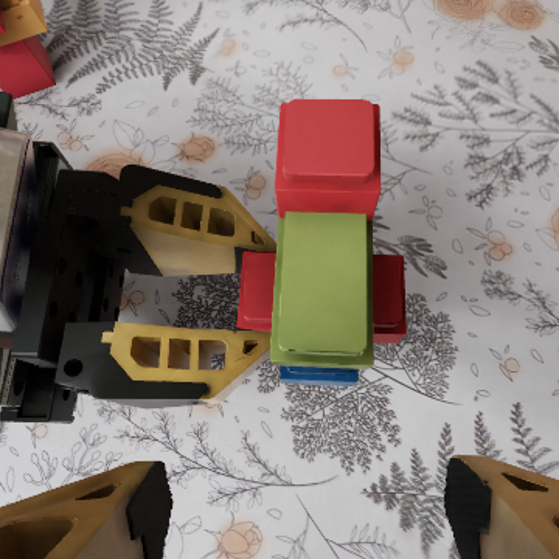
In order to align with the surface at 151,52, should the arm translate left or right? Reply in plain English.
Easy: left.
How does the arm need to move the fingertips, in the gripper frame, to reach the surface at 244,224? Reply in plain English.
The move is 2.4cm left, 2.4cm up and 11.2cm forward.
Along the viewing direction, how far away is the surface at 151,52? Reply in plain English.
That's 31.3cm.
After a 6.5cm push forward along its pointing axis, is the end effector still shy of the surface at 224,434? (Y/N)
Y
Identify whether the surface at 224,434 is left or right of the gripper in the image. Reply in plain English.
Left, I think.
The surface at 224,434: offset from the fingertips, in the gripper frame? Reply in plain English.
In gripper coordinates, the offset from the fingertips to the surface at 224,434 is 3.9cm left, 8.9cm down and 12.0cm forward.
